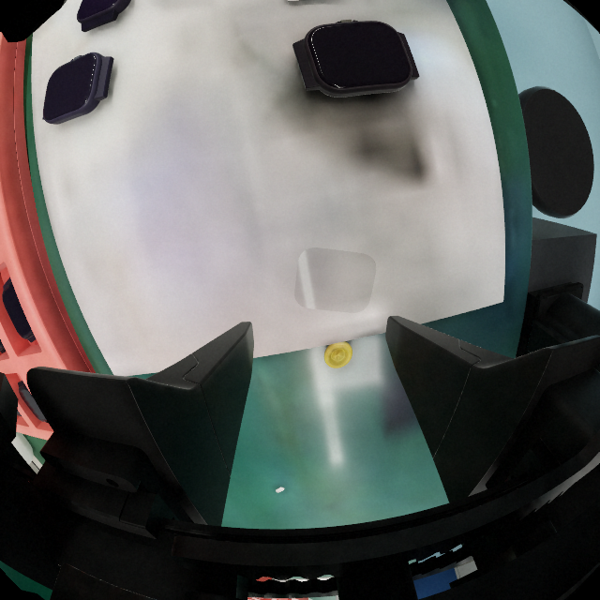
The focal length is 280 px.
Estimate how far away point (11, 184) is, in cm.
11.6
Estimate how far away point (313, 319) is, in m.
0.163
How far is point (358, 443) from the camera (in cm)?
21.3
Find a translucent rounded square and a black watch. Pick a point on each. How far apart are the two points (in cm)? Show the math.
Translucent rounded square: at (328, 270), depth ≈ 15.1 cm
Black watch: at (343, 59), depth ≈ 9.6 cm
Difference across the image ≈ 9.9 cm
Depth difference = 15.1 - 9.6 = 5.5 cm
Straight-line distance = sqrt(difference across the image^2 + depth difference^2) = sqrt(9.9^2 + 5.5^2) = 11.3 cm
